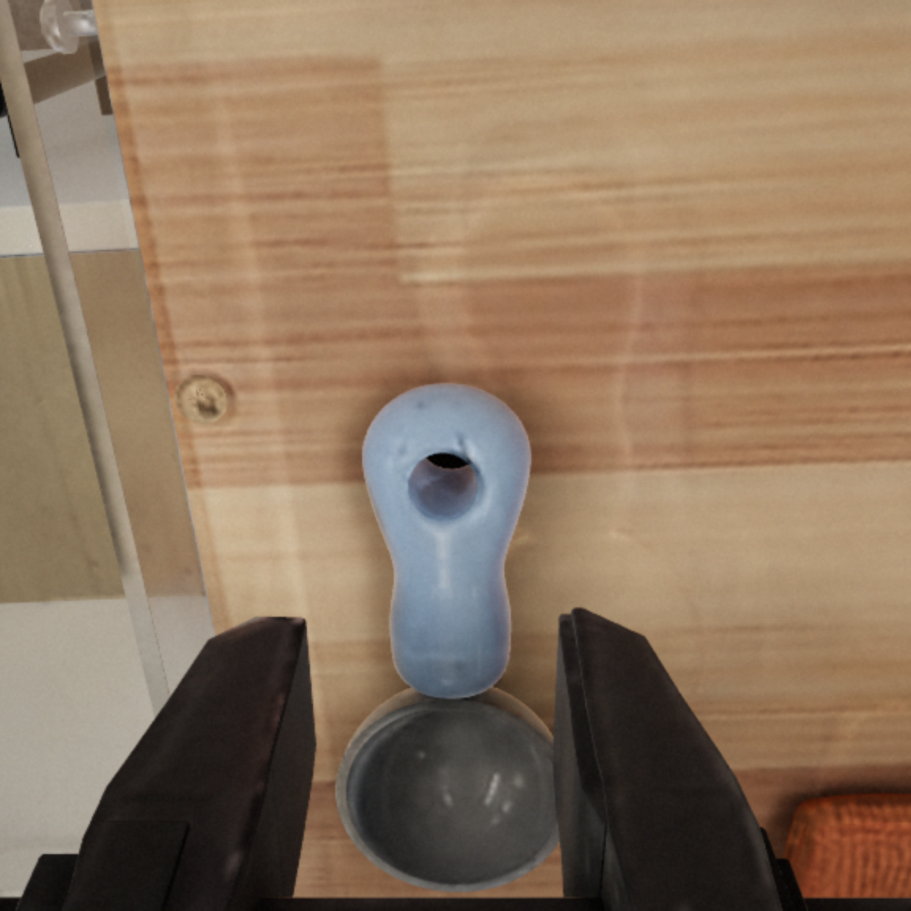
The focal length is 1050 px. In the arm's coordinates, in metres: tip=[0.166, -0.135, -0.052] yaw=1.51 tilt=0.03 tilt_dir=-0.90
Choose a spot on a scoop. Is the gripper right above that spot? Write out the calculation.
Scoop: pixel (481, 791)
Spot straight below the gripper: (431, 636)
Offset right in the image: about 0.008 m
Offset up in the image: about -0.044 m
Image right, in the arm's axes = (cos(yaw), sin(yaw)) = (cos(1.51), sin(1.51)) = (0.061, 0.998)
Image up, in the arm's axes = (-sin(yaw), cos(yaw)) = (-0.998, 0.061)
Move = offset right * image right + offset up * image up = 0.008 * (0.061, 0.998) + (-0.044) * (-0.998, 0.061) = (0.044, 0.005) m
New position = tip + move = (0.166, -0.135) + (0.044, 0.005) = (0.210, -0.130) m
Distance to move = sqrt(0.044^2 + 0.005^2) = 0.044 m
Lined up (within 0.02 m)? 0.044 >= 0.02, so no
